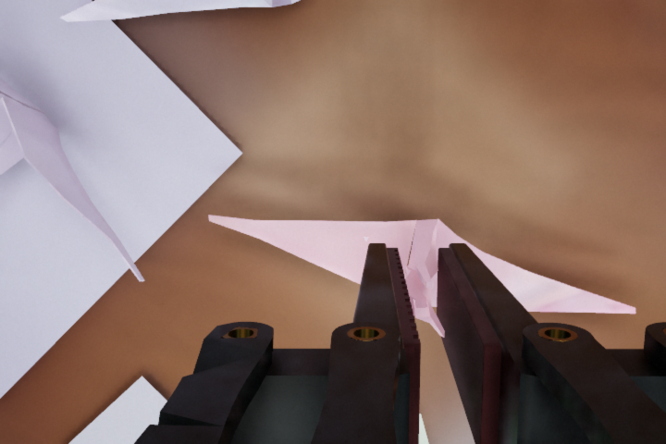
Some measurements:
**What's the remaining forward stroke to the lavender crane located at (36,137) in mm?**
37 mm or so.

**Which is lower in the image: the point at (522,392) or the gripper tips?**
In the image, the point at (522,392) appears lower than the gripper tips.

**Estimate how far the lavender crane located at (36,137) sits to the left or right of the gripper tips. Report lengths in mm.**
114 mm to the left, roughly.

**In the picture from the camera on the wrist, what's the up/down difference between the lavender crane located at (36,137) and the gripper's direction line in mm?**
36 mm up in the wrist view.

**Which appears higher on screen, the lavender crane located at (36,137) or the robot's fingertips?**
In the picture, the lavender crane located at (36,137) appears higher than the robot's fingertips.

